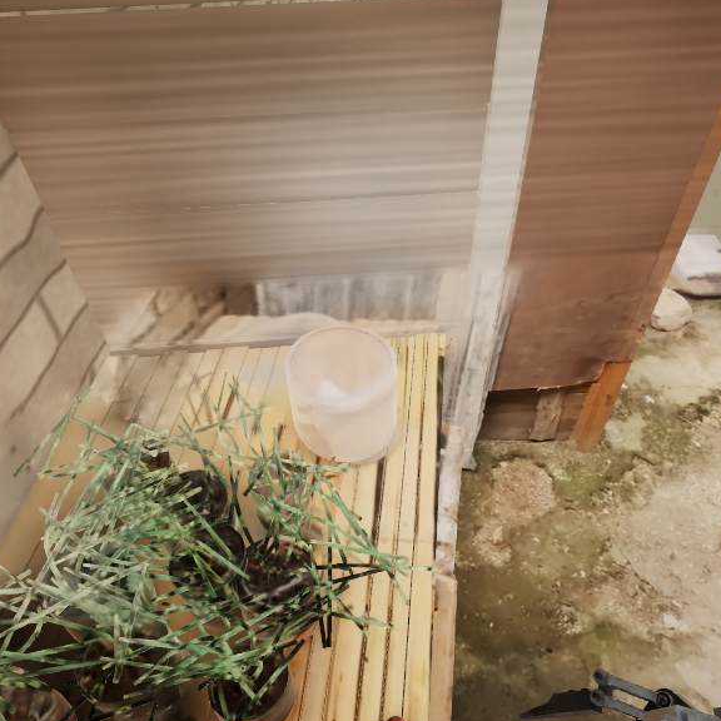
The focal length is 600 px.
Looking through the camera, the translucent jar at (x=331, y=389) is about 74 cm away.
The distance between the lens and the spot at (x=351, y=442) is 76 cm.
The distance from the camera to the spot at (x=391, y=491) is 77 cm.
